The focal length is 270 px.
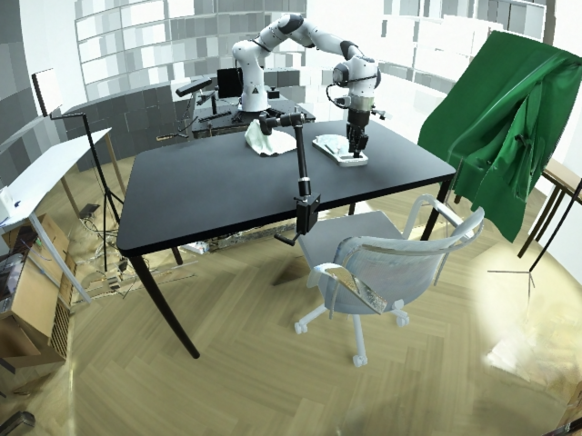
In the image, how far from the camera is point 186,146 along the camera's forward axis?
1132mm

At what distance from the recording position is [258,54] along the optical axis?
119.6cm

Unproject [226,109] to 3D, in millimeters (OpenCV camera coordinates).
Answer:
(-395, -670, 1550)

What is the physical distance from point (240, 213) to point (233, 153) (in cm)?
40.9

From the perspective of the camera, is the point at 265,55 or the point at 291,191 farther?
the point at 265,55

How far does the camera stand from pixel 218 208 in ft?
2.500

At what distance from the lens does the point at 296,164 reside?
97.8cm

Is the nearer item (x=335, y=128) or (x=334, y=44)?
(x=334, y=44)

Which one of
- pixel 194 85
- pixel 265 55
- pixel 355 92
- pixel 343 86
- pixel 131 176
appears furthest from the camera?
pixel 265 55

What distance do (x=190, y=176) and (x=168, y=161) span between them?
199 mm

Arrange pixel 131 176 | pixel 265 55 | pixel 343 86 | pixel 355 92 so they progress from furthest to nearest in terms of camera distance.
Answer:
pixel 265 55 → pixel 131 176 → pixel 343 86 → pixel 355 92

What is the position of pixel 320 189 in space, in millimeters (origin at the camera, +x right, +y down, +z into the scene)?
(93, -90, 846)

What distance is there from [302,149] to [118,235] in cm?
56.8

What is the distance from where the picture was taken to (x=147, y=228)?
687 mm

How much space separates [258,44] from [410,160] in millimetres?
907

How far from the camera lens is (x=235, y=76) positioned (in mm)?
1764

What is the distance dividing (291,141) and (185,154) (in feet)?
1.466

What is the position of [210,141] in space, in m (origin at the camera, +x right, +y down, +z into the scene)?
(-0.369, -0.352, 1.172)

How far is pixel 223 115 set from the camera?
1.420m

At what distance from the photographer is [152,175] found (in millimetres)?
925

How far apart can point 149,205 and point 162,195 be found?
60 millimetres

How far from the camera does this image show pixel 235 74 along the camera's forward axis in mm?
1747
